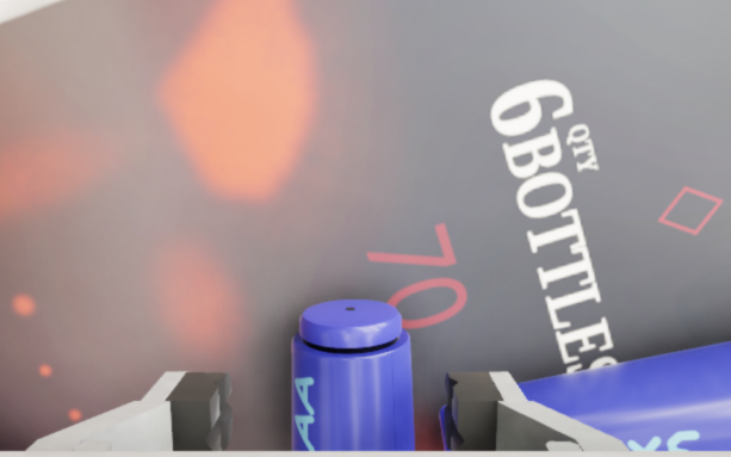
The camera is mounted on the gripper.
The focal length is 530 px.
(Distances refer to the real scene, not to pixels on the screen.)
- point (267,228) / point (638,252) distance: 11 cm
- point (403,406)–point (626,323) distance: 8 cm
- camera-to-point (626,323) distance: 16 cm
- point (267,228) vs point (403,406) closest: point (403,406)
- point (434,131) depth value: 15 cm
